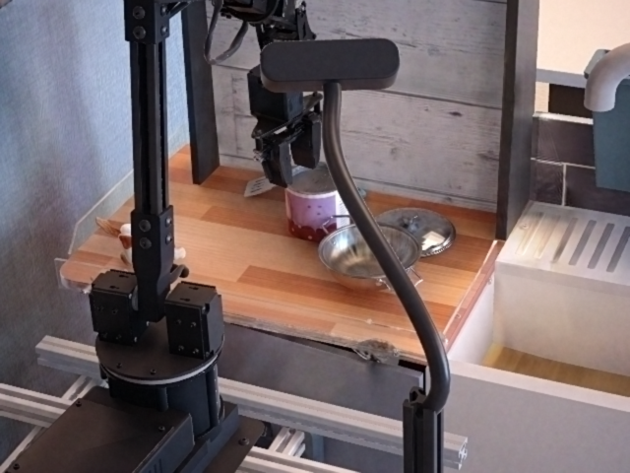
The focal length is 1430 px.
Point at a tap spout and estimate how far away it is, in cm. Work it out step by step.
Pixel: (610, 74)
Edge pixels: (592, 110), (624, 44)
Span in the image = √((624 - 592)² + (110 - 44)²) = 73 px
Real span ≈ 6.4 cm
Distance = focal length · real span / span in the image = 1430 · 6.4 / 73 = 125.4 cm
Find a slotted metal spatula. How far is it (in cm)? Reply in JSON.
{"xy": [252, 188], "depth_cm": 148.3}
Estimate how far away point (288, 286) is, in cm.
133.6
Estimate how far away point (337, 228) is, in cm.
139.7
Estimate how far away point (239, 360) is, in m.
1.34
